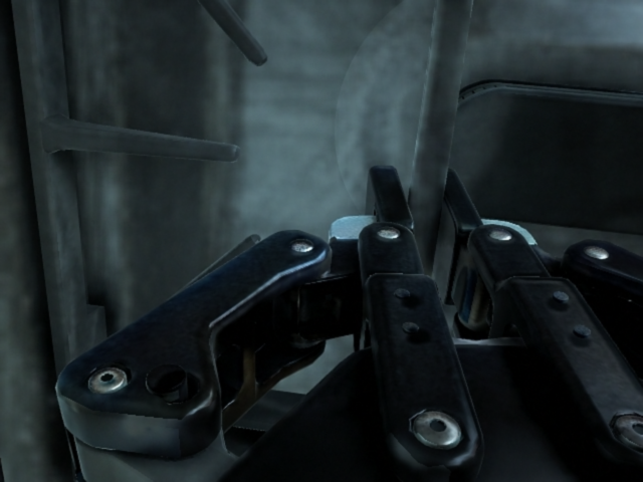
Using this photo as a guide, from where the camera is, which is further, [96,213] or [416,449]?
[96,213]

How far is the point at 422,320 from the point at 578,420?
26 millimetres

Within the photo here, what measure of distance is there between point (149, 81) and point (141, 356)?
16.0cm

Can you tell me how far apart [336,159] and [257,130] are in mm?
36

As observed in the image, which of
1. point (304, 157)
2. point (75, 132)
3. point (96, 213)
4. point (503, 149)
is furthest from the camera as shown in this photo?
point (304, 157)

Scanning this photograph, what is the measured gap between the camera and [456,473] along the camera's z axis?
7.0 centimetres

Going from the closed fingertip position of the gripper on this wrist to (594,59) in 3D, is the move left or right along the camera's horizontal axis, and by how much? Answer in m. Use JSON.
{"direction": "right", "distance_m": 0.076}

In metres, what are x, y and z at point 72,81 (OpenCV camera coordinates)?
(-0.088, -0.056, 0.213)

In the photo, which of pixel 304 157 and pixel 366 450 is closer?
pixel 366 450

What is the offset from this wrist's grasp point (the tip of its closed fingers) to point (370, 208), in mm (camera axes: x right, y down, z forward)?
(-11, 3, -12)

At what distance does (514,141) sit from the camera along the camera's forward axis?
210 mm

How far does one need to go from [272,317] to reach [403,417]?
0.187 feet

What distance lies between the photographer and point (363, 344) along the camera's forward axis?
108mm

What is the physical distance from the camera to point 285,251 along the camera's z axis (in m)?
0.118

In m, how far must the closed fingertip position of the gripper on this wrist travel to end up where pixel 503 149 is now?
0.060

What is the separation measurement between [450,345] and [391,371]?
1.1 centimetres

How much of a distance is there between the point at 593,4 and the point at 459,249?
14.3 centimetres

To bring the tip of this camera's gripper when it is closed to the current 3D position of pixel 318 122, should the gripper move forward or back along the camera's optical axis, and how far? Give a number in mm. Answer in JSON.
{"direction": "forward", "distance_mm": 84}

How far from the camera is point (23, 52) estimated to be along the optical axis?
0.596 feet

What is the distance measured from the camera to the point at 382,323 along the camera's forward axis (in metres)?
0.092

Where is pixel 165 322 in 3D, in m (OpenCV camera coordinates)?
(-0.025, 0.013, 0.097)

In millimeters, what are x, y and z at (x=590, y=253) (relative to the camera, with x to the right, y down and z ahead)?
(54, 3, 122)

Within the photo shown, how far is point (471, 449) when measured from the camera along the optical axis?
72 mm

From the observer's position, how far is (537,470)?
7.7cm

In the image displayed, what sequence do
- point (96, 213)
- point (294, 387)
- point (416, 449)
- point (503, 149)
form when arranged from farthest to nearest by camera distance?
point (294, 387) → point (96, 213) → point (503, 149) → point (416, 449)

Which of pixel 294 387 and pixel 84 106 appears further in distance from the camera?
pixel 294 387

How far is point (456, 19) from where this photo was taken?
0.126 meters
